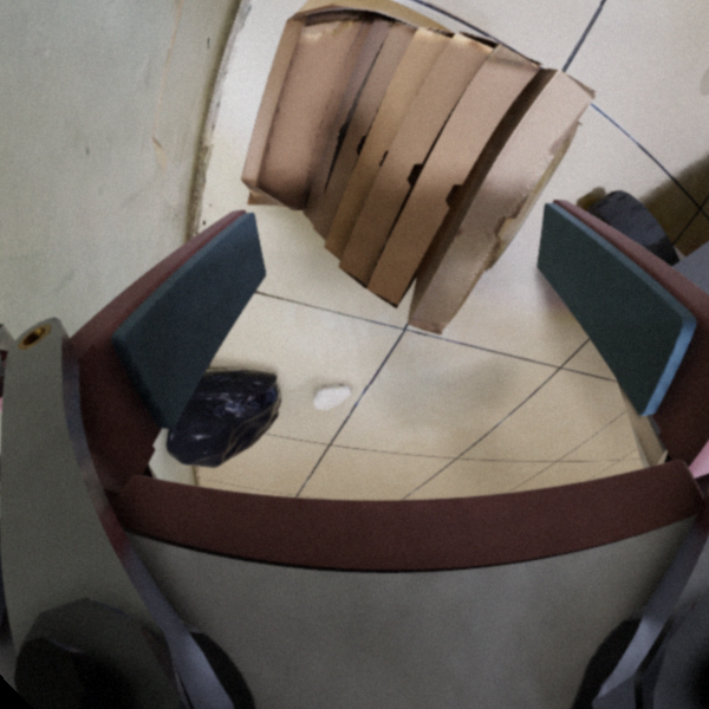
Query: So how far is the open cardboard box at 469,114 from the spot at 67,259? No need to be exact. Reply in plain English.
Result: The direct distance between the open cardboard box at 469,114 and the spot at 67,259 works out to 0.23m.
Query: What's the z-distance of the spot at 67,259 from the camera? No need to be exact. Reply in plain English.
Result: The z-distance from the camera to the spot at 67,259 is 0.16m.
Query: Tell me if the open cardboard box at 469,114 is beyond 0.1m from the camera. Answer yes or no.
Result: Yes.
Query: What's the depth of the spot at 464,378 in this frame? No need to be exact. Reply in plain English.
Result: The distance between the lens and the spot at 464,378 is 0.65m.
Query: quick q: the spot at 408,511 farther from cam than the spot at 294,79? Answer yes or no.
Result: No.
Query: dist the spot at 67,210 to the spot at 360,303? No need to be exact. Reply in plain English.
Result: Going straight from the spot at 67,210 to the spot at 360,303 covers 0.40m.
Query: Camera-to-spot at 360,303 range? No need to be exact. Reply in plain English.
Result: The depth of the spot at 360,303 is 0.51m.
